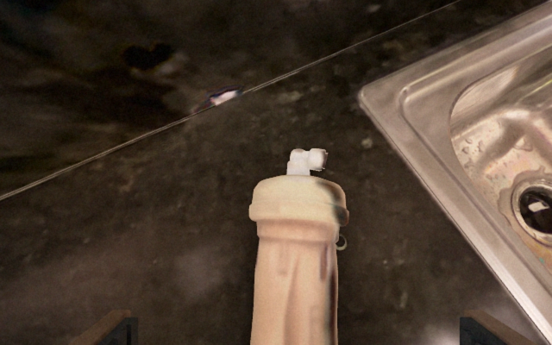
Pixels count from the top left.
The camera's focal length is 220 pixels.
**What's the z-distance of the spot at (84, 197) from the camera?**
That's 18.1 centimetres.

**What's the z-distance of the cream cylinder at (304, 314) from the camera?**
That's 10.7 centimetres.

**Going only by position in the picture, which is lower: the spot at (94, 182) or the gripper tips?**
In the picture, the gripper tips appear lower than the spot at (94, 182).

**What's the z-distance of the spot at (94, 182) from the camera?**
That's 18.6 centimetres.

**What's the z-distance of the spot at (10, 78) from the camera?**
That's 11.6 centimetres.

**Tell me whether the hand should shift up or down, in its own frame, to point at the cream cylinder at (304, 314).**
For pointing at the cream cylinder at (304, 314), the required vertical shift in the gripper's own frame is down.

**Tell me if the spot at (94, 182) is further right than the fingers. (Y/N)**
N

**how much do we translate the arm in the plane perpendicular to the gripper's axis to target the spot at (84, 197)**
Shift 16.1 centimetres to the left and 2.2 centimetres up.

